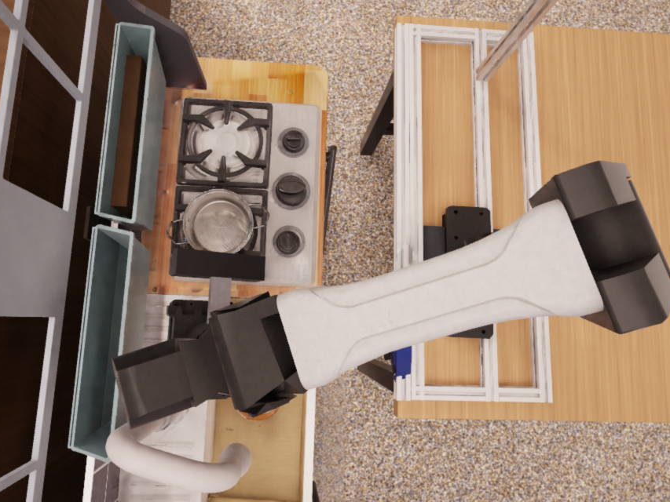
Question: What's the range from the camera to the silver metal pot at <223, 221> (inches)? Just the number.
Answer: 25.8

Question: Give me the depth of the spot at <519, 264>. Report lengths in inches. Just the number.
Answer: 10.2

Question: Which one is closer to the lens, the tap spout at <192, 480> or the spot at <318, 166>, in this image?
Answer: tap spout at <192, 480>

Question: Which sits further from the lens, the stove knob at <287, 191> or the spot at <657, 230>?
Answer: spot at <657, 230>

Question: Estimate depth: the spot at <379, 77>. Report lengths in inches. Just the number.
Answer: 52.7

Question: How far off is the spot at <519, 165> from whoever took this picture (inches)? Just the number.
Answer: 30.0

